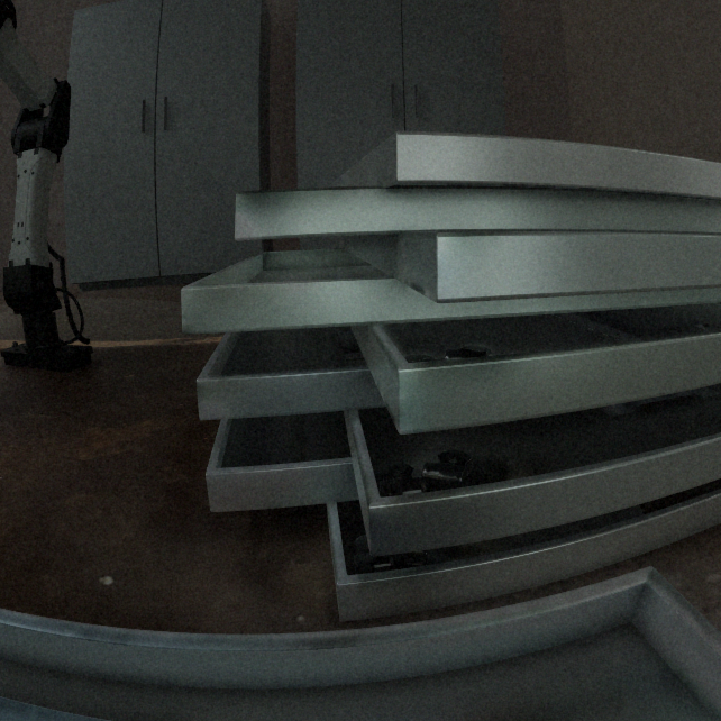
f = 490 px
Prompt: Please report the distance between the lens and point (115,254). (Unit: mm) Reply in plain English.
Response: Depth: 1893 mm.

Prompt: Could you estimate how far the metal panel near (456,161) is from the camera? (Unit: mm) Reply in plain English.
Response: Maybe 239 mm.

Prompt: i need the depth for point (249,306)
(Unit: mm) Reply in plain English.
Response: That's 296 mm.

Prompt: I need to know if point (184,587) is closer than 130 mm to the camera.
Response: No.

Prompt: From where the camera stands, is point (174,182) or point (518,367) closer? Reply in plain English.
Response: It looks like point (518,367) is nearer.

